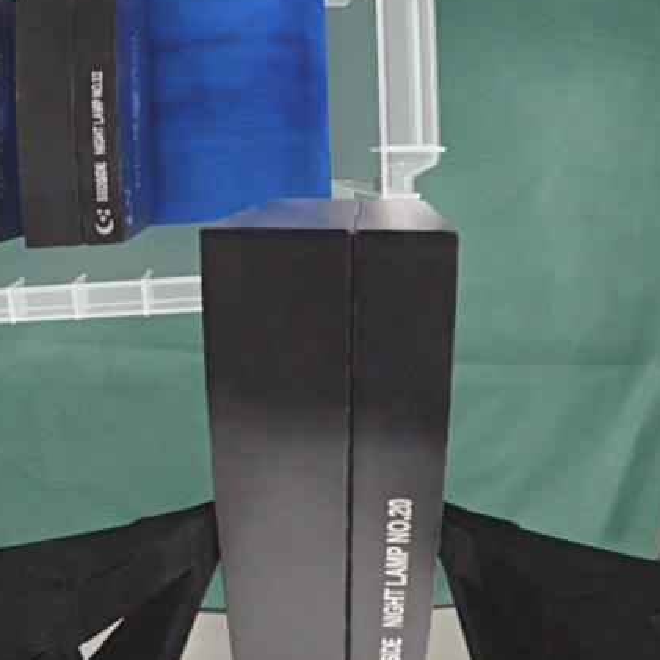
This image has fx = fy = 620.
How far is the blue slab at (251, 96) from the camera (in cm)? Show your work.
Real size ≈ 10.7 cm
Edge pixels: (150, 102), (327, 92)
Size in pixels = √((327 - 150)² + (102 - 92)²) = 177 px
Depth = focal length × real size / size in pixels = 620 × 10.7 / 177 = 37.5 cm
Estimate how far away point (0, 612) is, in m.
0.070
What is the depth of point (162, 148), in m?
0.360
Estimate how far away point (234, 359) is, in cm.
12.6
